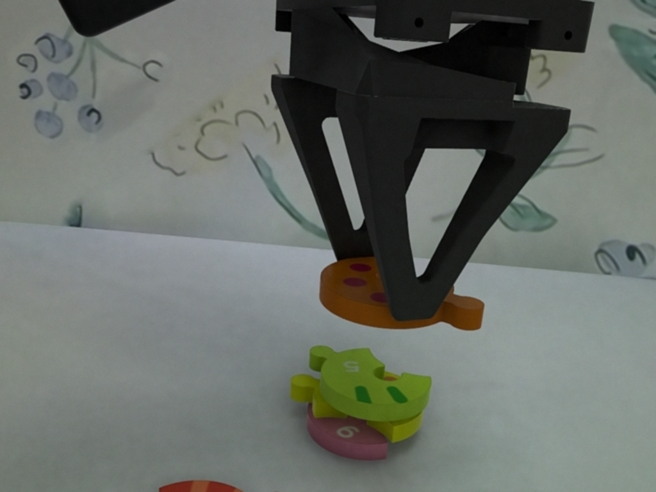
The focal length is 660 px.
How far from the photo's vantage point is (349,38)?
0.608 ft

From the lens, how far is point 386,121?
170 mm

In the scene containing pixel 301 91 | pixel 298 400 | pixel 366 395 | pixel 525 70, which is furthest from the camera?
pixel 298 400

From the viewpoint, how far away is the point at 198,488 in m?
0.238

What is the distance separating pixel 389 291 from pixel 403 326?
0.018 meters

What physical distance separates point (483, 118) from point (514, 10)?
0.028m

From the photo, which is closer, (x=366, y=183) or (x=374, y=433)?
(x=366, y=183)

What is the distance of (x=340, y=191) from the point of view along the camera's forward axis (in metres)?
0.251

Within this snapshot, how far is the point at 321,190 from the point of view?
24.9cm

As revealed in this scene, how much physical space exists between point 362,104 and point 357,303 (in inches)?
2.99

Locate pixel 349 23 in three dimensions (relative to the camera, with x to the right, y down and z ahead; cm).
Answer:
(0.7, -6.9, 20.5)

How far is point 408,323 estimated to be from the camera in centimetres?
22.1

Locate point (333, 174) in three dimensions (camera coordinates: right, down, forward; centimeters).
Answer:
(0.2, -2.7, 24.9)

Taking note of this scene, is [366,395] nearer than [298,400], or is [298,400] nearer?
[366,395]

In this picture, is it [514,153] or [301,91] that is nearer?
[514,153]

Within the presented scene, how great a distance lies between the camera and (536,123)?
0.186 metres

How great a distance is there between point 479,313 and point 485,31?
0.091 metres

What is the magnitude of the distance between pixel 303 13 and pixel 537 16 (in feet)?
0.246

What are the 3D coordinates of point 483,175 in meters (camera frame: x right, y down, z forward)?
(0.049, -0.022, 0.205)

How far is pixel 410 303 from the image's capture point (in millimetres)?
213

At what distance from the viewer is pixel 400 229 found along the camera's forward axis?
197mm

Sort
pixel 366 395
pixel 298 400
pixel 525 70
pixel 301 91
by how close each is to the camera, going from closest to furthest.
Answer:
pixel 525 70 → pixel 301 91 → pixel 366 395 → pixel 298 400

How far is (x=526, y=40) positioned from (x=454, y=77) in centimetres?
2.4
